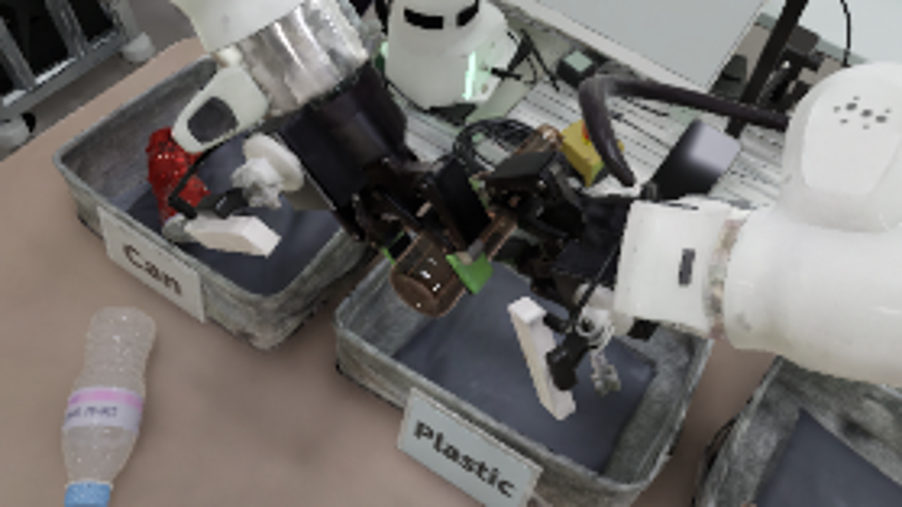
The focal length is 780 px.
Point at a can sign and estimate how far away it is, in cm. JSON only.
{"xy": [169, 276], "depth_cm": 71.9}
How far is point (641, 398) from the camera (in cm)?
73.5
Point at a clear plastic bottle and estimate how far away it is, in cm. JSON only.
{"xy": [98, 424], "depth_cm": 62.2}
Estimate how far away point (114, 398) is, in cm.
63.8
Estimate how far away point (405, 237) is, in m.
0.59
